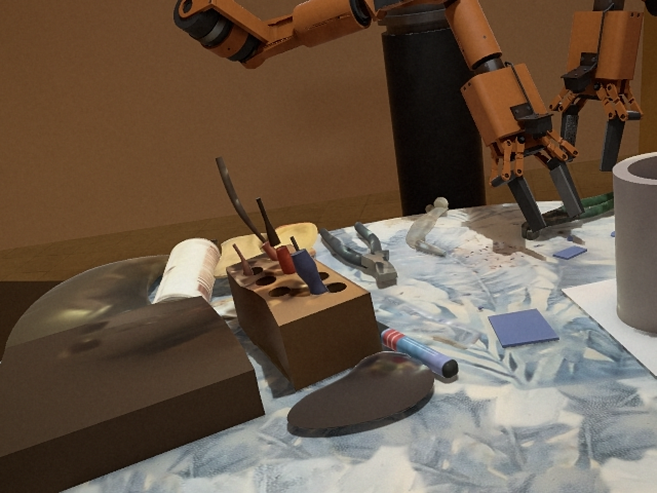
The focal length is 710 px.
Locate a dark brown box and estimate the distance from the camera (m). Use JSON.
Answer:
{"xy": [187, 375], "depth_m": 0.632}

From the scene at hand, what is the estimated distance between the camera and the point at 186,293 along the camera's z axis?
799mm

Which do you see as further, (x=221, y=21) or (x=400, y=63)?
(x=400, y=63)

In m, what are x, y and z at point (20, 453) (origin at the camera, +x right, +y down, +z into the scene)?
(-0.244, 0.164, 0.562)

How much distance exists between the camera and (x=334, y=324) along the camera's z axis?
0.67 m

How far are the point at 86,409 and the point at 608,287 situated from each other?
54.1 cm

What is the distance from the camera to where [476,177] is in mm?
1254

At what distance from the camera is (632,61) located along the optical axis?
0.88m

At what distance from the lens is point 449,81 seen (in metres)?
1.17

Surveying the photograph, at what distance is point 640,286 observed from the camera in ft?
2.16

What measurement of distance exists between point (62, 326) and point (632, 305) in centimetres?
61.7

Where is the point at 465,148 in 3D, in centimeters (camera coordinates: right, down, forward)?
(23.6, -16.9, 122.0)

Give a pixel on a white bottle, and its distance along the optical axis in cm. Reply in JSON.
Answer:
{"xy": [190, 281], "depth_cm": 82.8}

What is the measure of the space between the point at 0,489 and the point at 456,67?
0.91m

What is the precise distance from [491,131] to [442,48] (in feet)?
1.15

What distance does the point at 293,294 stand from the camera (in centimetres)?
70.1

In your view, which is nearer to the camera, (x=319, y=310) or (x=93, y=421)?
(x=93, y=421)

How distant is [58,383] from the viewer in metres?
0.65

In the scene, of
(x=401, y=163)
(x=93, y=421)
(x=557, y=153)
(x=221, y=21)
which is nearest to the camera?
(x=93, y=421)

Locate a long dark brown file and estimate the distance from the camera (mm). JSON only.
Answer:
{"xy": [229, 186], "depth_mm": 764}

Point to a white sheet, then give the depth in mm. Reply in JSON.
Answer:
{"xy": [602, 305], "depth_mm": 731}
